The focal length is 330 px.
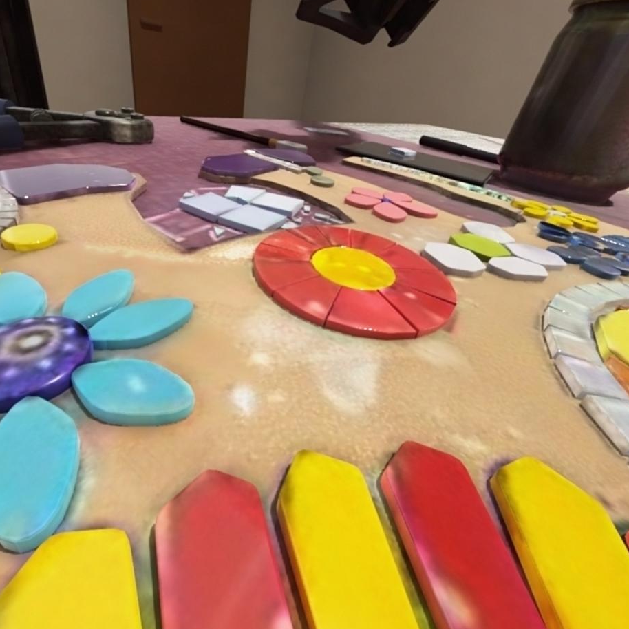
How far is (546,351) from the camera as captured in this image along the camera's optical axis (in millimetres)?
92

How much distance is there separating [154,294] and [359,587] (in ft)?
0.21

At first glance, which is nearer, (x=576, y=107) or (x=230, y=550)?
(x=230, y=550)

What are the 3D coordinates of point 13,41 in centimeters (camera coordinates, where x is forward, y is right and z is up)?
(35.4, -42.2, 38.1)

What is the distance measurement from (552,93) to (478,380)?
0.28 metres

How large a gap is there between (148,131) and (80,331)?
0.21m

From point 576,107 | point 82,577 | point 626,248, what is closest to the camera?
point 82,577

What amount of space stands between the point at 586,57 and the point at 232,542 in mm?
329

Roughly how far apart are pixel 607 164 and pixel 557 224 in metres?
0.11

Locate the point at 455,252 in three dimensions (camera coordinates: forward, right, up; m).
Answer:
(0.125, 0.048, 0.024)

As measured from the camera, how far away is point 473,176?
258 millimetres

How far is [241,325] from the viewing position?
0.07m

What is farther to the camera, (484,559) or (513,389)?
(513,389)

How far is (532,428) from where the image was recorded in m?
0.07

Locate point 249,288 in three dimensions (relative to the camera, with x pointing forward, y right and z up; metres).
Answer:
(0.087, -0.019, 0.008)

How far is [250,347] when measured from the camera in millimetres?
70

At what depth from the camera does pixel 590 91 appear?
227 mm

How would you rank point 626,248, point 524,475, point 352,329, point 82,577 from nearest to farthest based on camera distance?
point 82,577, point 524,475, point 352,329, point 626,248

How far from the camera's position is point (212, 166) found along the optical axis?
0.17 metres

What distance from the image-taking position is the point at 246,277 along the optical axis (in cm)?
9.1

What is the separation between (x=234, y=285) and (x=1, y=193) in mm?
94

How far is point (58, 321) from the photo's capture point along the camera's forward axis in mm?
59
